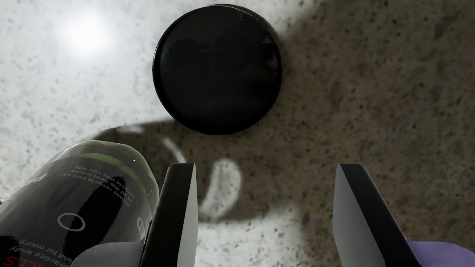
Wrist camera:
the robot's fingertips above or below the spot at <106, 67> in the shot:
below
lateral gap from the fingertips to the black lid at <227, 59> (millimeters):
left 14
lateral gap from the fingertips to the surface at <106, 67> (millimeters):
left 87
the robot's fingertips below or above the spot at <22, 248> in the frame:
above
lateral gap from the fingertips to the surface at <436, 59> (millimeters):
right 112
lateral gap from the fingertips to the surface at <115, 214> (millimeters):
left 64
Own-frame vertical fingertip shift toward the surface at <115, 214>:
down
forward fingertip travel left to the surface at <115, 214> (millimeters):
66
